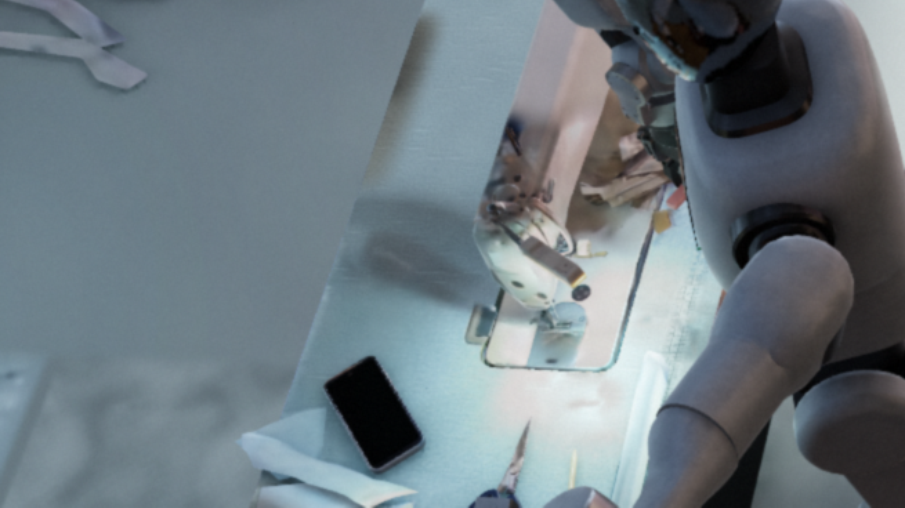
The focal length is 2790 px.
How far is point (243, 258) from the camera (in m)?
4.695
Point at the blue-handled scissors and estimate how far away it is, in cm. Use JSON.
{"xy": [509, 485], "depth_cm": 334.9}
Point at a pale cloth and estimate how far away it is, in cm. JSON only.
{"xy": [274, 453], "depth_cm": 347.1}
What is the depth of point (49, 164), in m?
4.979
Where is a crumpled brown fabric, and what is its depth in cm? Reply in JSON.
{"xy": [636, 193], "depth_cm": 355.2}
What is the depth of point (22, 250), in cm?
486.8
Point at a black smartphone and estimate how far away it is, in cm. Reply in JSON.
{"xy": [358, 405], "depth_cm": 349.1}
